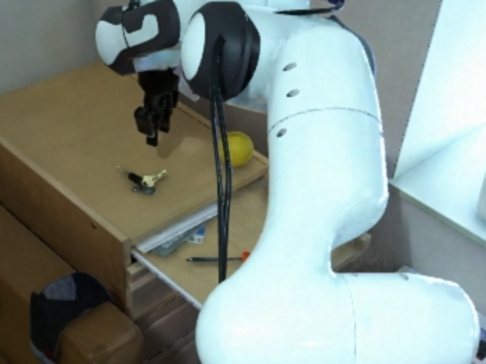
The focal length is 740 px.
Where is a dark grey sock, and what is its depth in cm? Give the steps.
Position in the image: (68, 298)
Edges: (30, 345), (93, 276)
Size in pixels = √((93 - 30)² + (345 - 276)²) = 93 px
Physical size ≈ 15.6 cm
Depth = focal length × physical size / size in pixels = 740 × 15.6 / 93 = 124.1 cm
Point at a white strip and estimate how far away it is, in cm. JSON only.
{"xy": [179, 226], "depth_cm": 139.9}
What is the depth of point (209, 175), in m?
1.479
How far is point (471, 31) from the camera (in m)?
1.354
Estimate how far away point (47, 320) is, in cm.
120.6
